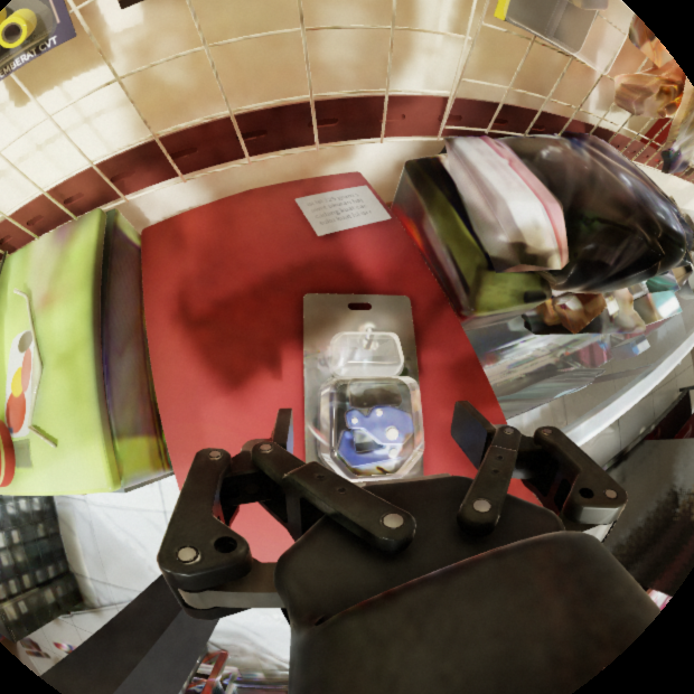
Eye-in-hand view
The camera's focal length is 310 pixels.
Prompt: Give the depth of the spot at column 59, row 233 relative to the camera. Measure in mm. Just the number.
Response: 153

Prompt: The wire rack at column 451, row 100 — depth? Measure in mm. Just the number.
Response: 157

Prompt: Where along the depth axis is the spot at column 272, row 214, counting from the camera? Measure in mm. Just the number.
Response: 229

Prompt: In the actual world, the spot at column 340, row 487 is how far from the wire rack at column 451, row 100? Measure in mm. Just the number.
Response: 236

Prompt: Give me the depth of the spot at column 340, row 487. Measure in mm. Just the number.
Response: 82

Prompt: The spot at column 251, row 140 from the spot at column 272, row 214, distance? Measure in mm. Just the number.
Response: 69

